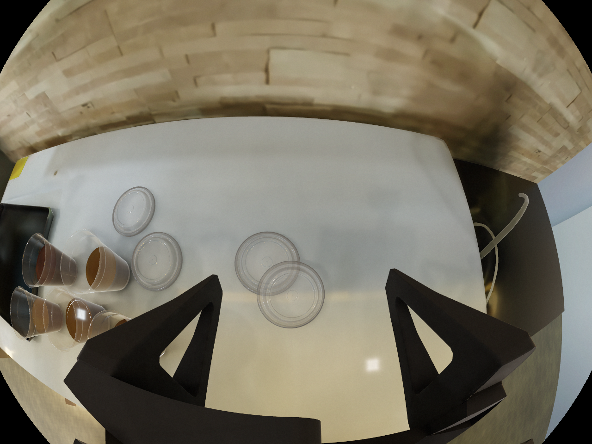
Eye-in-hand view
Measured side to side, is the clear plastic lid at pixel (273, 296) larger than 150 millimetres?
Answer: Nope.
Estimate how far from the lens the clear plastic lid at pixel (273, 296) is.
Answer: 287 millimetres.
Checking: how far is the grey cable at pixel (483, 252) from the clear plastic lid at pixel (273, 296)?
Answer: 439 millimetres.
